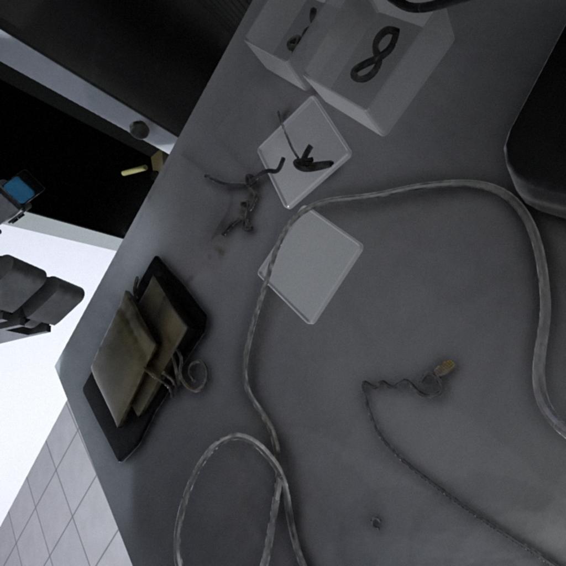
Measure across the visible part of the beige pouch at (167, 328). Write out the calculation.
Physical size ~ 8.7 cm
Endpoints: (153, 275), (182, 383)
Size in pixels = sqrt((182 - 153)**2 + (383 - 275)**2) = 112 px
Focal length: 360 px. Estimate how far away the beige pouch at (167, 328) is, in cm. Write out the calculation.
Distance from the camera = focal length * physical size / size in pixels = 360 * 8.7 / 112 = 28.0 cm
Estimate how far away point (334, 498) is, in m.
0.187
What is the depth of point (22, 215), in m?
0.376
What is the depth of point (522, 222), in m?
0.160
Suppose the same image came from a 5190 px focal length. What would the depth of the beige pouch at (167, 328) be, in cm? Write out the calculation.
Distance from the camera = focal length * physical size / size in pixels = 5190 * 8.7 / 112 = 403.2 cm
